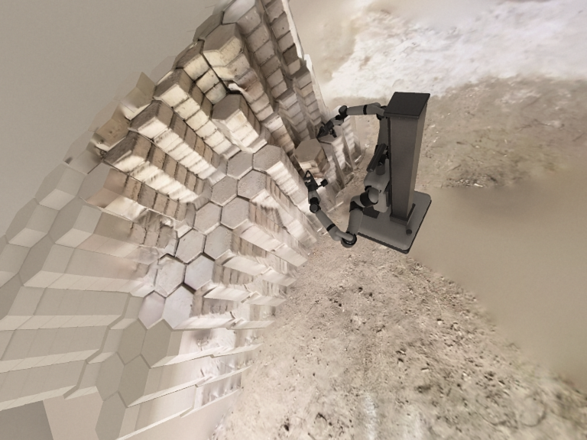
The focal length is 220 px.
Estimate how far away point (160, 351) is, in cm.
114.4
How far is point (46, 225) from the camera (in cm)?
100.8
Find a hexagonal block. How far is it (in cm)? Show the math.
Position in the image: (312, 156)
Opposite edges: (297, 161), (321, 146)
Apparent size = sqrt((321 - 297)^2 + (161 - 146)^2) = 28 px
True size: about 19.7 cm
Depth = focal length * true size / apparent size = 220 * 19.7 / 28 = 154.8 cm
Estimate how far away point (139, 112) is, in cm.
111.7
